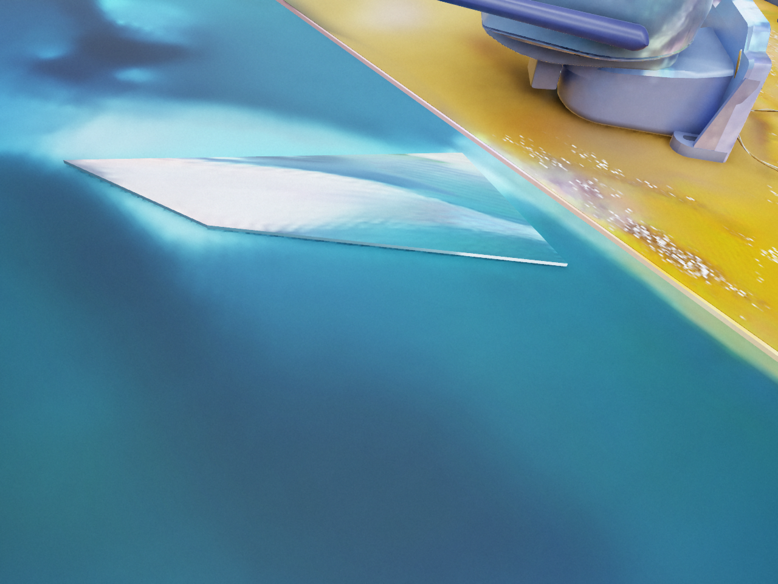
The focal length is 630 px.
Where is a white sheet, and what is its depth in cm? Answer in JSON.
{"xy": [461, 219], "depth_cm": 32.8}
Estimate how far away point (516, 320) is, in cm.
29.8
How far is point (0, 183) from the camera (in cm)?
31.1
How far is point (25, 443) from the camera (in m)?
0.226
